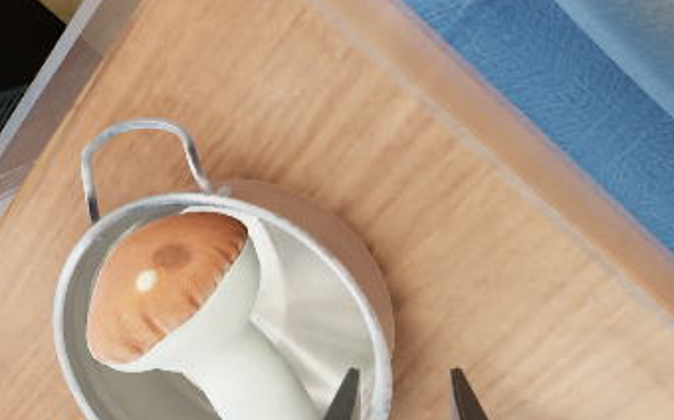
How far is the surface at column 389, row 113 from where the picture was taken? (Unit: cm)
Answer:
18.8 cm
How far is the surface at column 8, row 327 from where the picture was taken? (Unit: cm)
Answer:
25.4 cm
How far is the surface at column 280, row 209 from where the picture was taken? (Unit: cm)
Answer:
18.8 cm
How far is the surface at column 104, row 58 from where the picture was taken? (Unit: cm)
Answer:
20.7 cm
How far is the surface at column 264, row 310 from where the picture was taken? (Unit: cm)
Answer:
22.0 cm
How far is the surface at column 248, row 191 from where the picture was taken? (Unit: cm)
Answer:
19.3 cm
